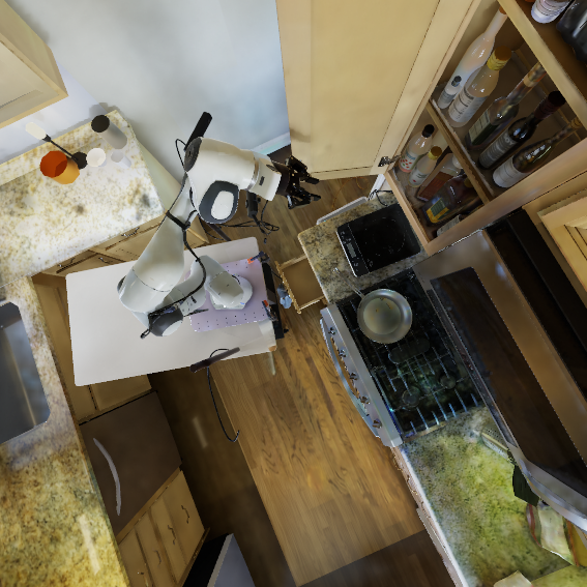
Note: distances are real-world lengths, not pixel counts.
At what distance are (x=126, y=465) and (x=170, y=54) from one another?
7.732 feet

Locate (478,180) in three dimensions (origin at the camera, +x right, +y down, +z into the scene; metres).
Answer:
(0.443, -0.272, 0.661)

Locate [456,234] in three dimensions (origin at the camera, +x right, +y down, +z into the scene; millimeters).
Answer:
(463, -170, 791)

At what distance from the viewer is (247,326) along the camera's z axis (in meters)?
1.461

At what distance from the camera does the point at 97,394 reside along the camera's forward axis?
5.740 ft

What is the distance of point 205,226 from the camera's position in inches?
98.76

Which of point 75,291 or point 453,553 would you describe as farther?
point 75,291

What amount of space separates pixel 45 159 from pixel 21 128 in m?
0.164

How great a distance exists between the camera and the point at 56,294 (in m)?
1.797

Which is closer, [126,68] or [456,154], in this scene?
[456,154]

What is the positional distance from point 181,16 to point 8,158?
128.1 cm

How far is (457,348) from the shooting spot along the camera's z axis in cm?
87.9

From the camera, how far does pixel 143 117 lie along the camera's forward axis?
1701mm

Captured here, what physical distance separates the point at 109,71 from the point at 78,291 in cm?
116.4

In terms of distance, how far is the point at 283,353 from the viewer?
2.361m

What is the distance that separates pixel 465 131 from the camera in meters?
0.671

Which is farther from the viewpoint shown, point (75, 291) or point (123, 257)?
point (123, 257)
